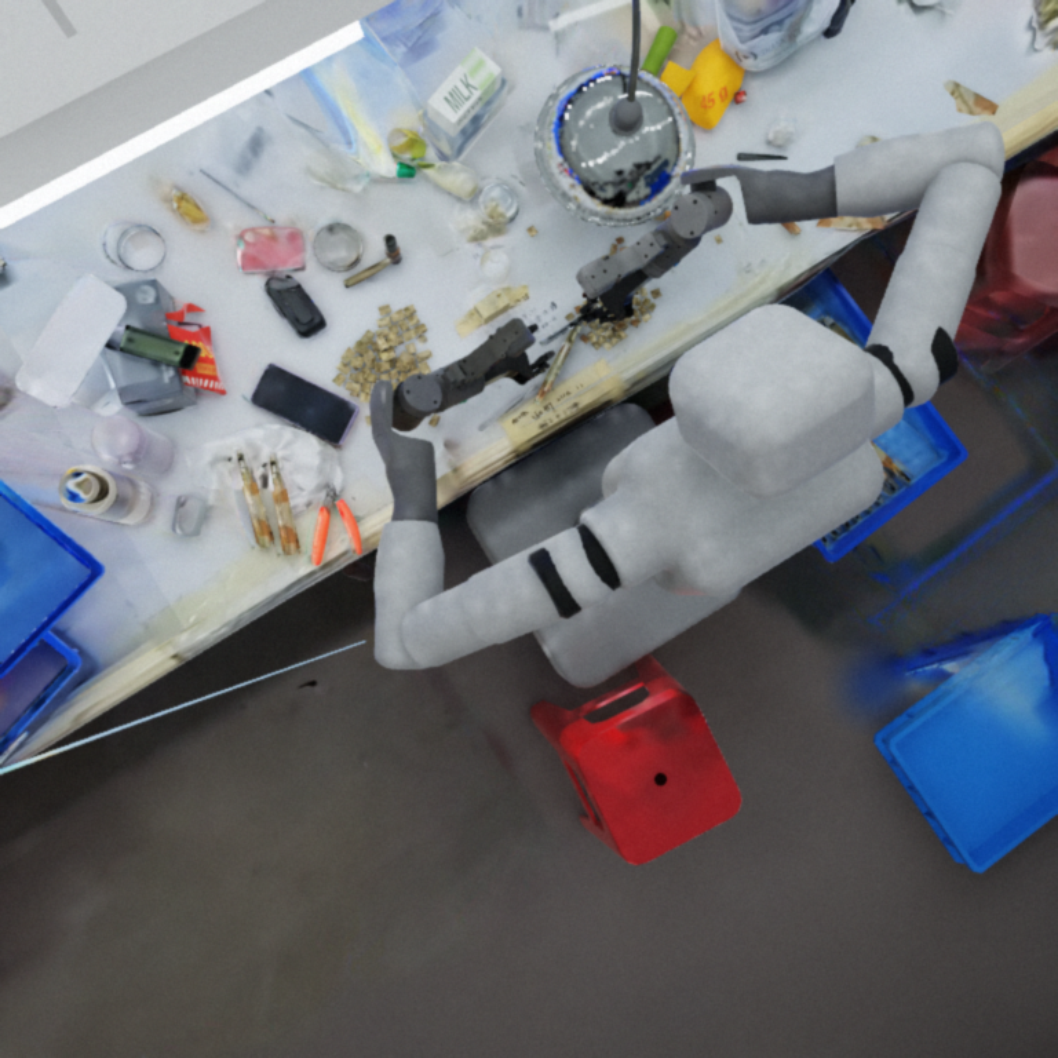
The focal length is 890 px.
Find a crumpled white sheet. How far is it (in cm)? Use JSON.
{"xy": [313, 471], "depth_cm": 144.7}
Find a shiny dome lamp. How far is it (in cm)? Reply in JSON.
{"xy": [621, 157], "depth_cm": 130.5}
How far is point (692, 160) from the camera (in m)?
1.395
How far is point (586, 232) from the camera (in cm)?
153.0
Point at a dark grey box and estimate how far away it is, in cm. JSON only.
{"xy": [148, 365], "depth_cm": 137.5}
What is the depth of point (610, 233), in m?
1.534
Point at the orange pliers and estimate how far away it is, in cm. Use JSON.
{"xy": [320, 529], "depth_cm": 144.4}
